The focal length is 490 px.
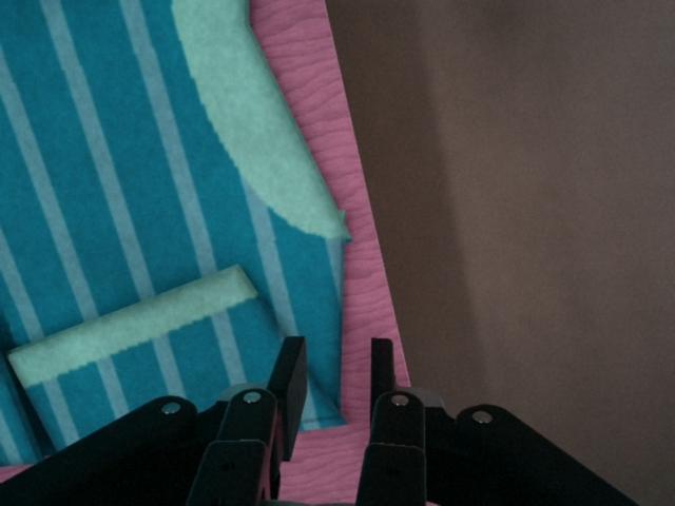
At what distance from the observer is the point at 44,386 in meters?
0.20

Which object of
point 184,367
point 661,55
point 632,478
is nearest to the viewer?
point 184,367

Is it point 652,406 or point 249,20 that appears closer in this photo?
point 249,20

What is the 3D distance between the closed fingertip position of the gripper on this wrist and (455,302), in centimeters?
14.9

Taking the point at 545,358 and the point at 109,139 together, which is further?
the point at 545,358

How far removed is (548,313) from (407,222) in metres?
0.10

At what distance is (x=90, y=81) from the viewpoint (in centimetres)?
17.5

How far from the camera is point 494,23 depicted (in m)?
0.25

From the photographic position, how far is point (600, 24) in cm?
25.0

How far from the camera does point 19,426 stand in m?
0.21

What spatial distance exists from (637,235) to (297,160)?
0.21 m

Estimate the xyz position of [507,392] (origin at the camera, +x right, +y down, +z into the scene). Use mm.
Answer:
(109, 89, 310)

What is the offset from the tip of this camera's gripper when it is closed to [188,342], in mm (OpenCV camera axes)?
(-60, -2, 30)

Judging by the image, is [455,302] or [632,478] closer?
[455,302]

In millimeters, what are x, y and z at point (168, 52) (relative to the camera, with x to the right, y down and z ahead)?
(-59, -70, 171)

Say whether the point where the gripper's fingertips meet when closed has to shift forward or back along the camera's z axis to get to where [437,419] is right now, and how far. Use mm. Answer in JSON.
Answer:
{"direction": "back", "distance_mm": 45}

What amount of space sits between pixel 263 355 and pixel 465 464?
10.6 centimetres

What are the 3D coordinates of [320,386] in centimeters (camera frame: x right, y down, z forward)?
(-0.7, 5.5, 19.9)

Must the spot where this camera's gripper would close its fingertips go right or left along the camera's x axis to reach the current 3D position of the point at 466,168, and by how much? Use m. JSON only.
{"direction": "right", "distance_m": 0.072}

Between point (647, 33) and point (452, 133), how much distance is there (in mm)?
108

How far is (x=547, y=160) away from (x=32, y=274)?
10.17 inches

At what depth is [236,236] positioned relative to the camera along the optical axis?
0.19m

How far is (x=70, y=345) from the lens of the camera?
7.81 inches

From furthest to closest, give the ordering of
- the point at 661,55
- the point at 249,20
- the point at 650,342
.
1. the point at 650,342
2. the point at 661,55
3. the point at 249,20

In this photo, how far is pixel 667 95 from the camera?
0.850 feet

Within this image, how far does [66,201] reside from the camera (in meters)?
0.19

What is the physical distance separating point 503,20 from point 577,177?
9.4cm
